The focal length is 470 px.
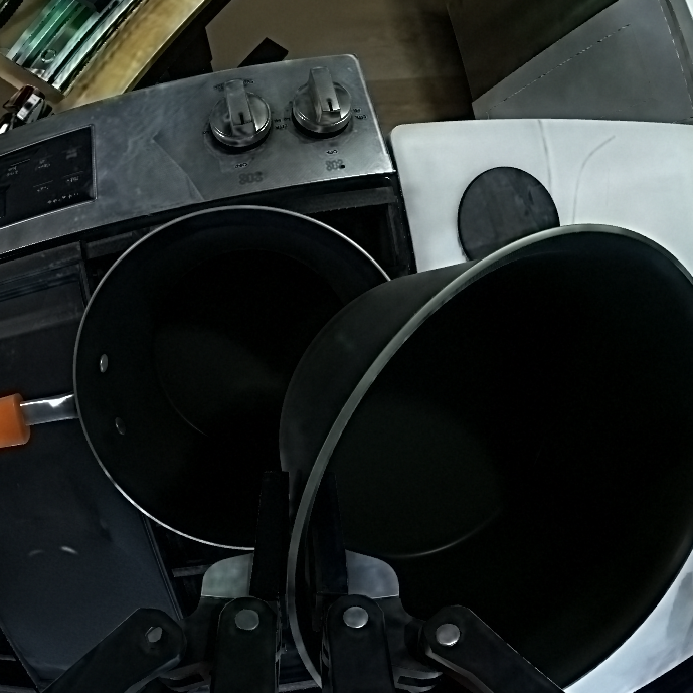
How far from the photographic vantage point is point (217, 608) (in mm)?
88

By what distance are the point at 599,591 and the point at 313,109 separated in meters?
0.378

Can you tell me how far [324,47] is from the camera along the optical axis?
120.0cm

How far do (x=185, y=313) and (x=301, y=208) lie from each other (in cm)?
12.1

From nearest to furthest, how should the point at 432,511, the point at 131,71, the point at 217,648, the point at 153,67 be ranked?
the point at 217,648 → the point at 432,511 → the point at 131,71 → the point at 153,67

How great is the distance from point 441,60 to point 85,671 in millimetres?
1564

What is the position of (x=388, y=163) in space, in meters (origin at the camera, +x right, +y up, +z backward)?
(0.038, 0.155, -0.382)

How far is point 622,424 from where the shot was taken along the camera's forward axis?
19.3cm

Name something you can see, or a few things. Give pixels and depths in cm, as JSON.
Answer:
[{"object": "cast iron grate", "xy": [388, 195], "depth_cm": 36.7}, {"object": "dark pot", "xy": [225, 352], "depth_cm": 35.9}]

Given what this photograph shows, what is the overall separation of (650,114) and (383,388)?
28.80 inches

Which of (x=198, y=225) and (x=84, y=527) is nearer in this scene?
(x=198, y=225)

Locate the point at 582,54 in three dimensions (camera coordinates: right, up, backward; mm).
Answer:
(461, 539, -701)

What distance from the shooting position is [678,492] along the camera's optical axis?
6.29 inches

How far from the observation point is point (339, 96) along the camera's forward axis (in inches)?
14.17

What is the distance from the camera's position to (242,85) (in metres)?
0.331

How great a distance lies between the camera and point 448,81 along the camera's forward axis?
1.279 m

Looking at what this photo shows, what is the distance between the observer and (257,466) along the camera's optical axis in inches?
13.61

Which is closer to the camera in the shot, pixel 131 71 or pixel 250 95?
pixel 250 95
